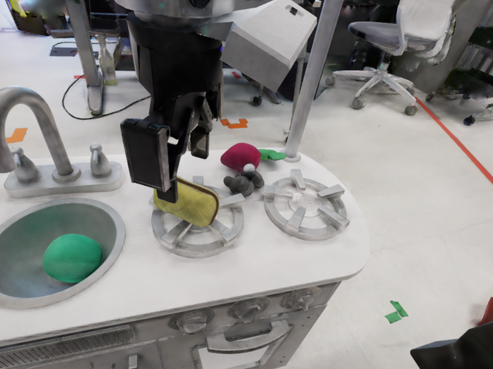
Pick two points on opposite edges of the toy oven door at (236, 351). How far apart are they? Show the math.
True size ≈ 25.3 cm
Edge pixels: (163, 367), (305, 336)
Size in the image = √((305 − 163)² + (367 − 336)²) = 145 px
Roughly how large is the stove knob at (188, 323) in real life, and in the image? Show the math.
True size ≈ 3.6 cm
Edge pixels: (176, 323), (205, 323)
Size in the image = 205 − 176 = 29 px
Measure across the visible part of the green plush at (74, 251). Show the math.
True size ≈ 6.2 cm
Edge pixels: (66, 282), (79, 234)
Size in the image = √((79 − 66)² + (282 − 234)²) = 50 px
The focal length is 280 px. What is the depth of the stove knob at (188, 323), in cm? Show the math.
Depth = focal length × true size / size in the image = 280 × 3.6 / 29 = 34.8 cm
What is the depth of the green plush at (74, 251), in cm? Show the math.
Depth = focal length × true size / size in the image = 280 × 6.2 / 50 = 34.7 cm
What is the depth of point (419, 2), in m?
1.592
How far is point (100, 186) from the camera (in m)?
0.423
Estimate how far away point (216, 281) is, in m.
0.338
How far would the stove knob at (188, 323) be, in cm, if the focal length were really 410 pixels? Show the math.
Depth = focal length × true size / size in the image = 410 × 3.6 / 29 = 50.9 cm
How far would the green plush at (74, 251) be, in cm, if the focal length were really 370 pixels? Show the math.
Depth = focal length × true size / size in the image = 370 × 6.2 / 50 = 45.9 cm
